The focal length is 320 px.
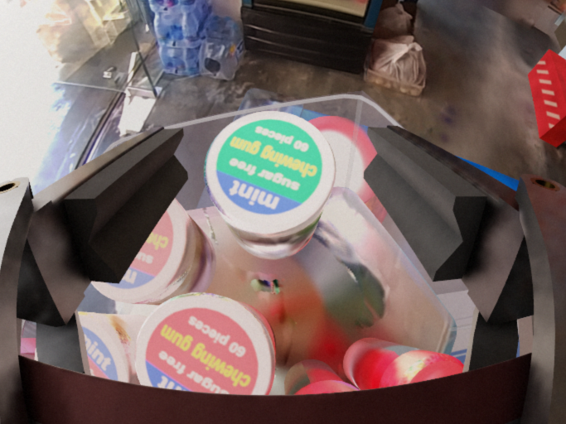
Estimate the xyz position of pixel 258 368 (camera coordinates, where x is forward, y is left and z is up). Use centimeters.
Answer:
(9.8, 0.8, -5.3)

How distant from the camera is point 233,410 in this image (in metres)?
0.017

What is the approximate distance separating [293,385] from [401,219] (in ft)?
0.286

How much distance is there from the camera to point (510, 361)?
0.061ft

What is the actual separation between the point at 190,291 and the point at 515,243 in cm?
13.5

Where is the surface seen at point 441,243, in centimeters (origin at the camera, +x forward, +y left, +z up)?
(6.1, -3.3, -0.7)

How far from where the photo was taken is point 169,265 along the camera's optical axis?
0.114 m

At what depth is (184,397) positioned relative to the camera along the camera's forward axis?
0.018m

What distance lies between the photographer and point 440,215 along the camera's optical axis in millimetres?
64

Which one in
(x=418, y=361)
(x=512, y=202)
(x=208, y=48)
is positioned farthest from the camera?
(x=208, y=48)

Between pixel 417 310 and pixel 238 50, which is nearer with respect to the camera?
pixel 417 310

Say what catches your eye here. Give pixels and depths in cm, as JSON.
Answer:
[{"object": "chewing gum tub", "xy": [255, 190], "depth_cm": 11.5}]

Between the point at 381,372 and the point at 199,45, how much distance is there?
4.590 ft

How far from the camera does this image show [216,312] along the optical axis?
0.339 feet

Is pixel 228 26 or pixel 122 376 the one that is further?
pixel 228 26

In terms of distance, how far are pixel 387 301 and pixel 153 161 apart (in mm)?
151

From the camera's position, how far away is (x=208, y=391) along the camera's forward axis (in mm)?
95

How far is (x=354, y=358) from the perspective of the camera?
14.2cm
